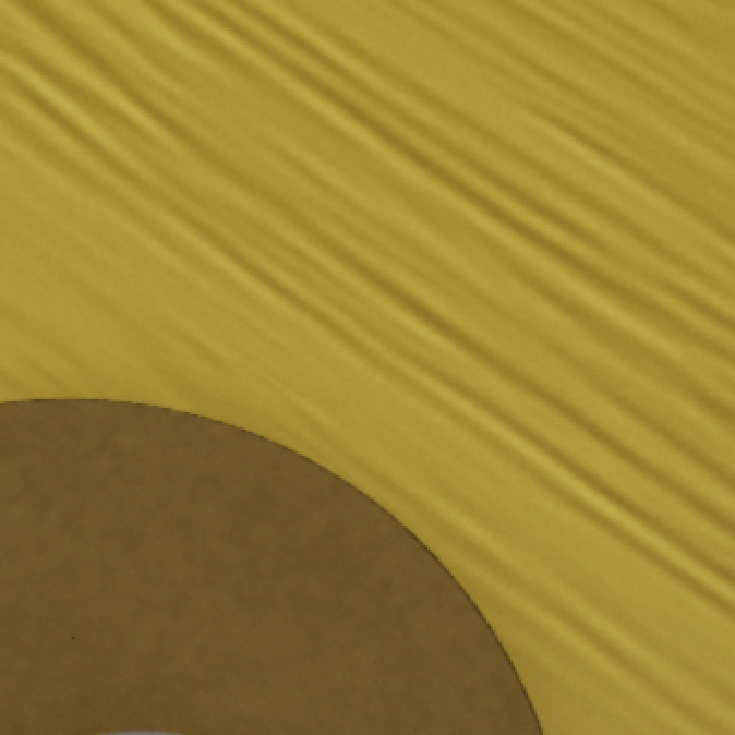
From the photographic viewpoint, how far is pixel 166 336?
0.225 m

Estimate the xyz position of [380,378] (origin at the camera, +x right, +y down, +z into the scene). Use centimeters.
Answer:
(0.1, 0.1, 22.5)

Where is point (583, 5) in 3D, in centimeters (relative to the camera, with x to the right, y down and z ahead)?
(2.9, -4.8, 25.8)

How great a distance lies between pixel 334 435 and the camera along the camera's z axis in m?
0.221

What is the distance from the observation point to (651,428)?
0.739ft

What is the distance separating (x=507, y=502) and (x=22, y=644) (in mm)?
56

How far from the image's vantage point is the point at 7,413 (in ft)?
0.703

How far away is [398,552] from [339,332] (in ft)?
0.100

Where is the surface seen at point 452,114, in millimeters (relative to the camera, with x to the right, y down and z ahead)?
(11, -32, 246)

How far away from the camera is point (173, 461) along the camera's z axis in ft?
0.699

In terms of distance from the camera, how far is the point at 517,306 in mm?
232

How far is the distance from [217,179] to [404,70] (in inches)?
1.18

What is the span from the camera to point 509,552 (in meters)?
0.215

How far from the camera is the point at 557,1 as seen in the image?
25.8 cm

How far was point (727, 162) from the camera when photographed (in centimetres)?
24.6
